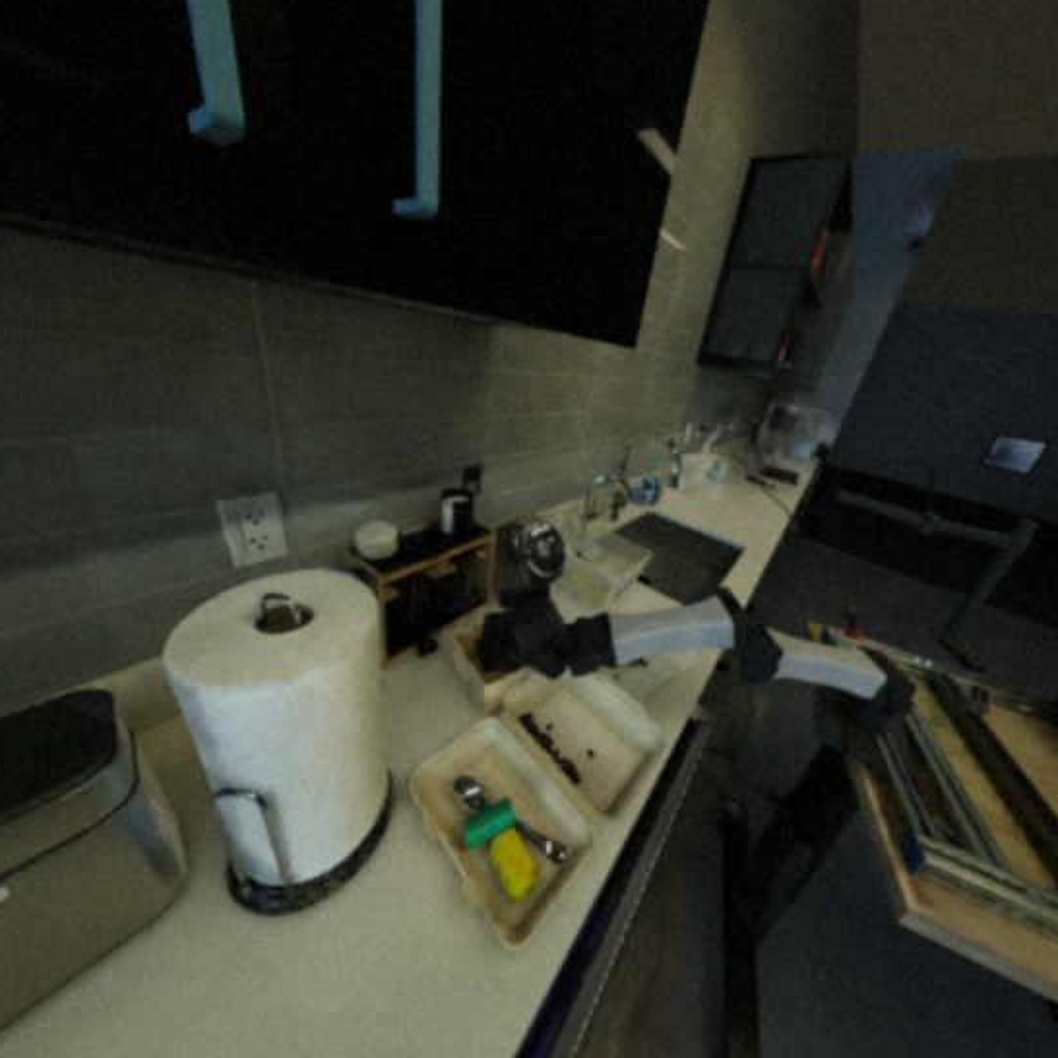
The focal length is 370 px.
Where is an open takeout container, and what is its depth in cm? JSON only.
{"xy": [640, 746], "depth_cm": 58.6}
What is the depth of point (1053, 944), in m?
0.453
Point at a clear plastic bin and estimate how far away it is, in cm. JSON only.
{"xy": [590, 586], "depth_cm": 91.0}
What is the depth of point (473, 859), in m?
0.449
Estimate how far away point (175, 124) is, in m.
0.176
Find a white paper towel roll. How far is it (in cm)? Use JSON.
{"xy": [316, 781], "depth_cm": 34.1}
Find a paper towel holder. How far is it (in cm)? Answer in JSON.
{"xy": [243, 898], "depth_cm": 38.7}
